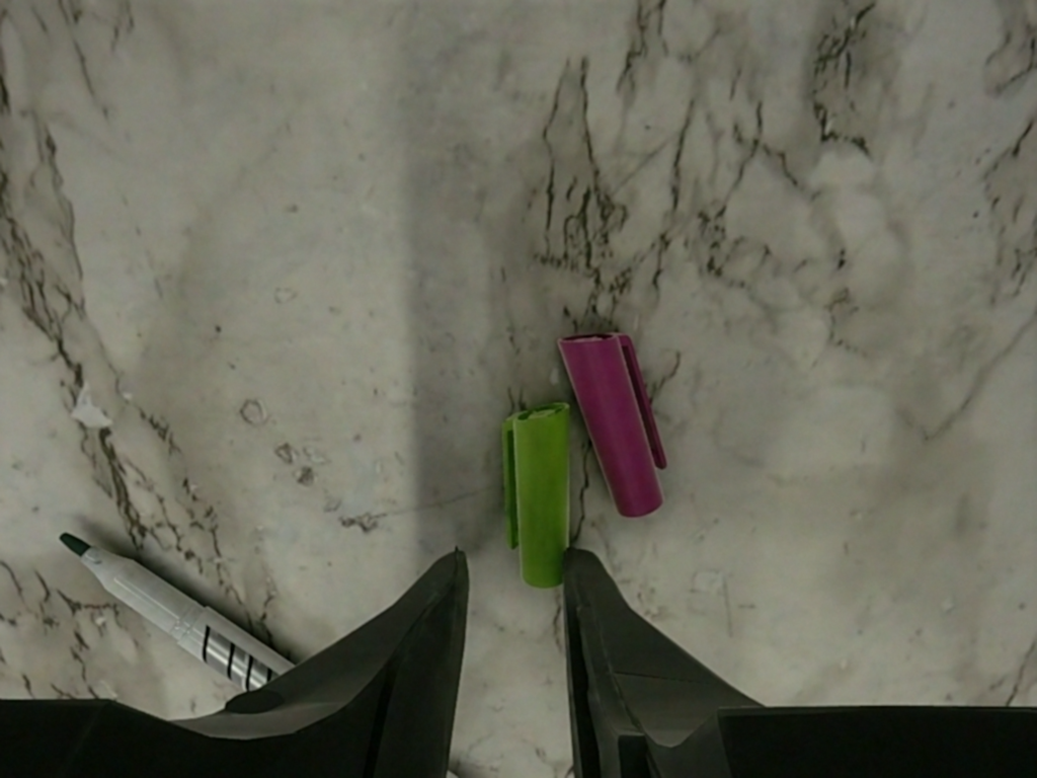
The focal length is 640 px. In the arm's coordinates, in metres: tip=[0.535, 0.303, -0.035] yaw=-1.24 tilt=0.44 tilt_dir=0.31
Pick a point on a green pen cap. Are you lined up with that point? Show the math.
Green pen cap: pixel (543, 426)
Where the gripper would land: (514, 522)
Error right in the image: about 0.007 m
Error up in the image: about 0.026 m
Image right, in the arm's axes = (cos(yaw), sin(yaw)) = (cos(-1.24), sin(-1.24)) = (0.325, -0.946)
Image up, in the arm's axes = (-sin(yaw), cos(yaw)) = (0.946, 0.325)
Move = error right * image right + error up * image up = 0.007 * (0.325, -0.946) + 0.026 * (0.946, 0.325) = (0.027, 0.002) m
Target = tip + move = (0.535, 0.303) + (0.027, 0.002) = (0.562, 0.305) m
Distance to move = sqrt(0.027^2 + 0.002^2) = 0.027 m
Lined up (within 0.02 m)? 0.027 >= 0.02, so no
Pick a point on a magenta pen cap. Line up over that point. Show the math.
Magenta pen cap: pixel (621, 394)
Where the gripper would land: (514, 522)
Error right in the image: about 0.024 m
Error up in the image: about 0.032 m
Image right, in the arm's axes = (cos(yaw), sin(yaw)) = (cos(-1.24), sin(-1.24)) = (0.325, -0.946)
Image up, in the arm's axes = (-sin(yaw), cos(yaw)) = (0.946, 0.325)
Move = error right * image right + error up * image up = 0.024 * (0.325, -0.946) + 0.032 * (0.946, 0.325) = (0.038, -0.012) m
Target = tip + move = (0.535, 0.303) + (0.038, -0.012) = (0.573, 0.291) m
Distance to move = sqrt(0.038^2 + (-0.012)^2) = 0.040 m
Lined up already (within 0.02 m)? 0.040 >= 0.02, so no
